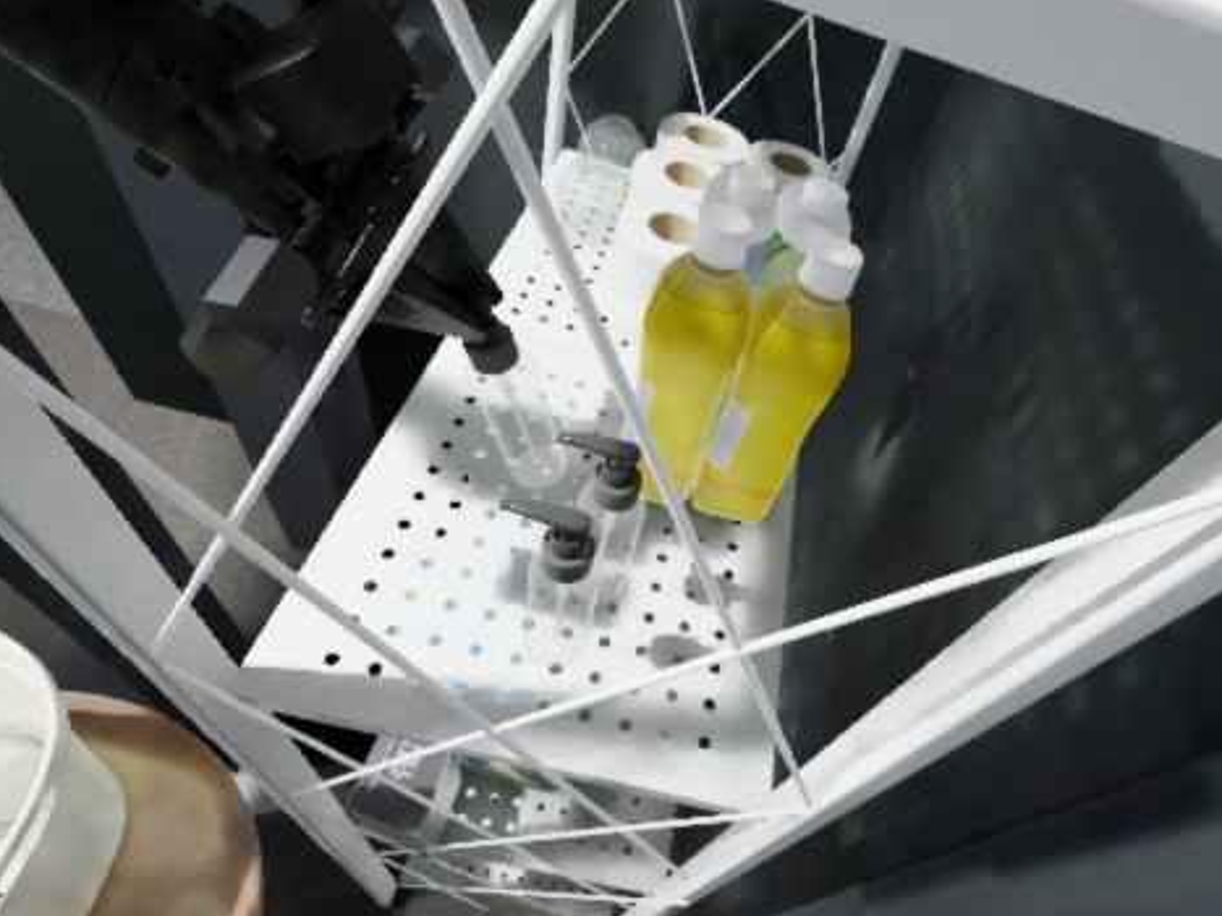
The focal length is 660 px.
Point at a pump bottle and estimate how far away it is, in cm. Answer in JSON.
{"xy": [508, 383], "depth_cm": 36.6}
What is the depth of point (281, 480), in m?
1.116
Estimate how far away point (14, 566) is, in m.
0.571
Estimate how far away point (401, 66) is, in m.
0.244
